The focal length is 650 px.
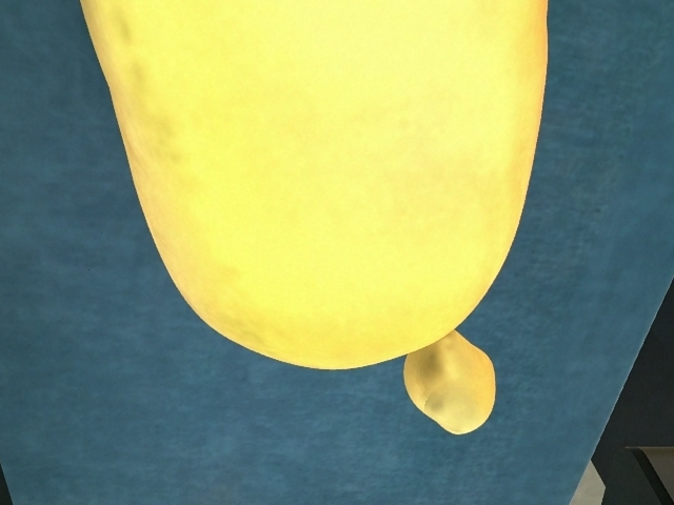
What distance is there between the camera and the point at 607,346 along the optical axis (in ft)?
1.059

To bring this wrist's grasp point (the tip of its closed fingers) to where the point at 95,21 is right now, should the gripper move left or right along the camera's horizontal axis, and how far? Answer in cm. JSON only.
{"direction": "left", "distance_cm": 4.0}

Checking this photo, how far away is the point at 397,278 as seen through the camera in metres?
0.138

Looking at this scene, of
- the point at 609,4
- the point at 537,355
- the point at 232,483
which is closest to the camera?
the point at 609,4

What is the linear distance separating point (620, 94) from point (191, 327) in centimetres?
20.9

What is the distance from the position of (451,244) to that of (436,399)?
0.060 m

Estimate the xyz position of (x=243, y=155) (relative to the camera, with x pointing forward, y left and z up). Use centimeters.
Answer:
(12.7, 1.8, 1.9)

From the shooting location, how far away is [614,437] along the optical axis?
533 mm

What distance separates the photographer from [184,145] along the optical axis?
0.128 metres

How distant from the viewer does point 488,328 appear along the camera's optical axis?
0.313 meters

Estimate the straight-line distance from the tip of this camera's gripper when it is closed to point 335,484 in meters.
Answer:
0.272

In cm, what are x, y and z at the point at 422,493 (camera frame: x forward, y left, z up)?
(36.2, -4.7, -13.3)

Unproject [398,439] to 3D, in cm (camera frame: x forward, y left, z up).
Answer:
(34.2, -3.2, -9.8)

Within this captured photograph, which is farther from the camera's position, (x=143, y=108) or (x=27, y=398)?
(x=27, y=398)

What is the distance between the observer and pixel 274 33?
11.9 cm

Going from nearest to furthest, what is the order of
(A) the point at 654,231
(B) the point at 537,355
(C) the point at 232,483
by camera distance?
(A) the point at 654,231 → (B) the point at 537,355 → (C) the point at 232,483

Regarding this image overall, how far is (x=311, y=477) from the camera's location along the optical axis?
0.350m

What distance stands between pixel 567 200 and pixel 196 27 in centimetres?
21.0

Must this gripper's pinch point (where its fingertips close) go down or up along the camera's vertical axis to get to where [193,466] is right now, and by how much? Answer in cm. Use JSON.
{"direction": "down", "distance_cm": 8.0}

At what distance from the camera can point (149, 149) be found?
134 mm

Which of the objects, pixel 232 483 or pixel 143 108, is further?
pixel 232 483

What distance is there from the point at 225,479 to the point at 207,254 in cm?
23.8

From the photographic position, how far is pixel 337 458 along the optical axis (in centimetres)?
34.5

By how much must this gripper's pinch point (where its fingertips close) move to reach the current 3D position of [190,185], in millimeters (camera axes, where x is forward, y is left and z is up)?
(35, 26, 45)

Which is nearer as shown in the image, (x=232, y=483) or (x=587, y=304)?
(x=587, y=304)

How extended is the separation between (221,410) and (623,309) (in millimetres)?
201

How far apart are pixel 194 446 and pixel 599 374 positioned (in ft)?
0.685
